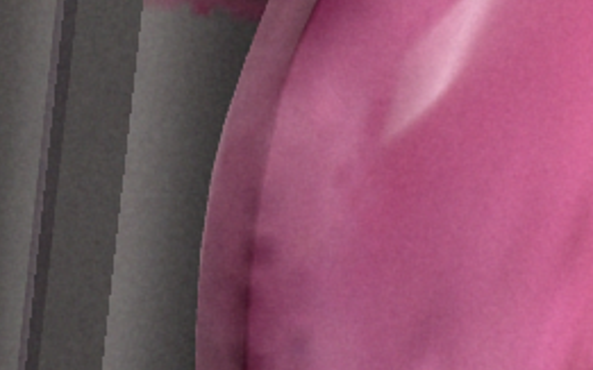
- the spot at (x=244, y=85) to the spot at (x=439, y=130) straight line (m): 0.01
- the spot at (x=446, y=253) depth from viewpoint (m): 0.07
- camera range to the spot at (x=569, y=119) (m): 0.08
